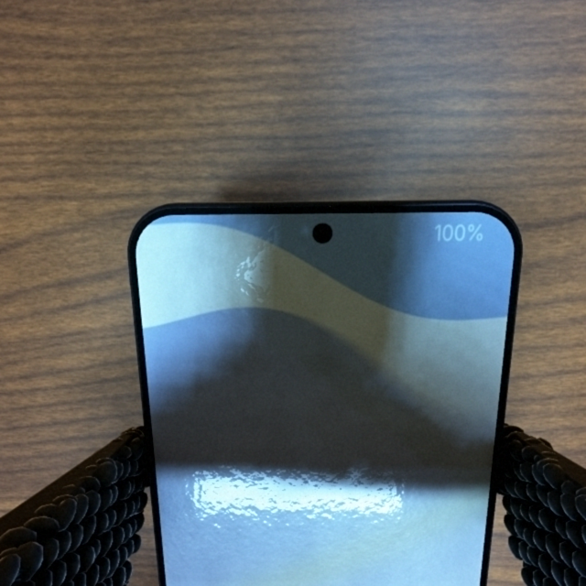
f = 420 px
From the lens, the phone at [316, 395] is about 8.6 centimeters away.
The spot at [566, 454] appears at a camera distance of 16.3 centimeters.
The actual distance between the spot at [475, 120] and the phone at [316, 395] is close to 10.7 centimeters.
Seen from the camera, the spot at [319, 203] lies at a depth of 7.8 centimeters.
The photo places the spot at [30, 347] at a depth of 16.3 centimeters.
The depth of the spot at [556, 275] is 14.8 centimeters.
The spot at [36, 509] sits 6.4 centimeters from the camera.
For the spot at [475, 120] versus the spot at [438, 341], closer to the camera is the spot at [438, 341].
